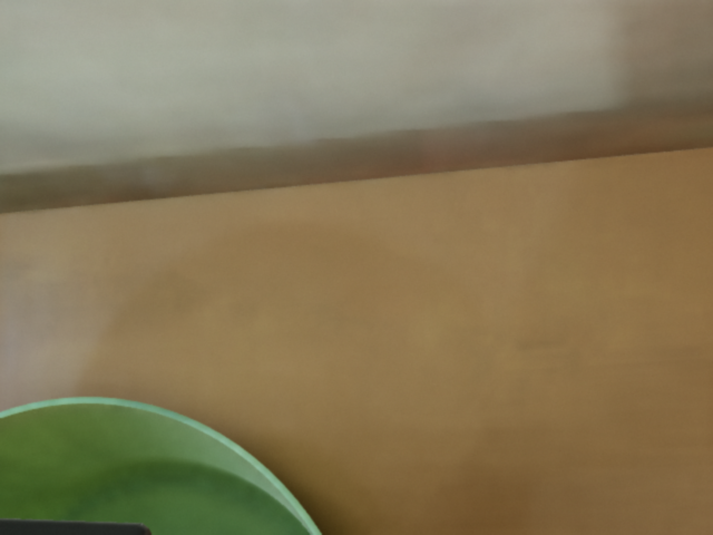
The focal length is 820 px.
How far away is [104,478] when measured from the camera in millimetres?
206

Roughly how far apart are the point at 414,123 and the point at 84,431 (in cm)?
13.1

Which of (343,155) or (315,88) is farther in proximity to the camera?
(343,155)

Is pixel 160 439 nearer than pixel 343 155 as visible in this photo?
Yes

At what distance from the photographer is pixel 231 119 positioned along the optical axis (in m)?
0.243

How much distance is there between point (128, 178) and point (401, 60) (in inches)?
4.39

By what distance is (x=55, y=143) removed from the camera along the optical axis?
25.3 cm

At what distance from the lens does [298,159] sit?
271 millimetres

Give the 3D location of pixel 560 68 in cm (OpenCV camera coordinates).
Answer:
(5.6, -5.4, 22.4)

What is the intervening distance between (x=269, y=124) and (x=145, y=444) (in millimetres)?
104

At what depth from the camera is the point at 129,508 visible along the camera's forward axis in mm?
206

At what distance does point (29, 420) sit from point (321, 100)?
0.117m

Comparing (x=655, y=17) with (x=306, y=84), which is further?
(x=306, y=84)

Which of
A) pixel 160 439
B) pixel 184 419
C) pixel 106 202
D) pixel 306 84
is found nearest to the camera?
pixel 184 419

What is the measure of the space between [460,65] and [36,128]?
12.6cm

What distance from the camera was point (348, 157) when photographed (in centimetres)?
27.1

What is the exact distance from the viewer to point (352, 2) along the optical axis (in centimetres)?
19.3

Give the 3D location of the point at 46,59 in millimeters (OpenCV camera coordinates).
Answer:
(-79, -53, 210)

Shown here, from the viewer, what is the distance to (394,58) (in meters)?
0.216

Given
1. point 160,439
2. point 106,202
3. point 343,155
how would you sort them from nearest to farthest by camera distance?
point 160,439 → point 343,155 → point 106,202

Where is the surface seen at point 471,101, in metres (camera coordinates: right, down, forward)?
(0.033, -0.048, 0.239)

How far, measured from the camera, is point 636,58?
0.723 ft

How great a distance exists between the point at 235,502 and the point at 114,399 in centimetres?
5.1
